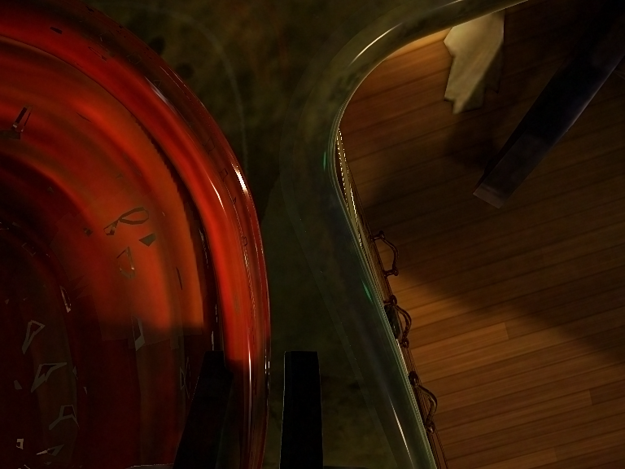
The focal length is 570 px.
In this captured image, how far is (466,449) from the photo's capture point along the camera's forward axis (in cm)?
155.6

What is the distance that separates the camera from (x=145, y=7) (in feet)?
0.688

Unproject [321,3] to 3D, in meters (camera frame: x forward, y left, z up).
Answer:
(0.210, -0.003, 0.085)

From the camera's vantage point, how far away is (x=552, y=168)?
1.207m

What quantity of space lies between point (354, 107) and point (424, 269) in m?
0.412

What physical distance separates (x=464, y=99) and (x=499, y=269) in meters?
0.410

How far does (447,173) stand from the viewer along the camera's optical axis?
3.968ft

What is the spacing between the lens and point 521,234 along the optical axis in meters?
1.275

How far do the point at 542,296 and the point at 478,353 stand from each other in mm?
211

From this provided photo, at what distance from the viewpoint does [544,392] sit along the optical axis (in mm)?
1472

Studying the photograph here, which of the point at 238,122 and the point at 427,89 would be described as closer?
the point at 238,122

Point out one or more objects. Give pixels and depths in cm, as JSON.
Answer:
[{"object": "paper", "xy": [484, 35], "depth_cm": 108.6}]

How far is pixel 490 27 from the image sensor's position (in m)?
1.079

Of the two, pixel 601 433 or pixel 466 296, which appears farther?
pixel 601 433

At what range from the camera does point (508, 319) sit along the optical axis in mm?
1373

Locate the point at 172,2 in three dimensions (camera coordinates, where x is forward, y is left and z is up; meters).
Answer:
(0.209, 0.052, 0.085)

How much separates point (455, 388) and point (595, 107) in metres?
0.751

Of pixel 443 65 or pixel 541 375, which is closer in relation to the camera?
pixel 443 65
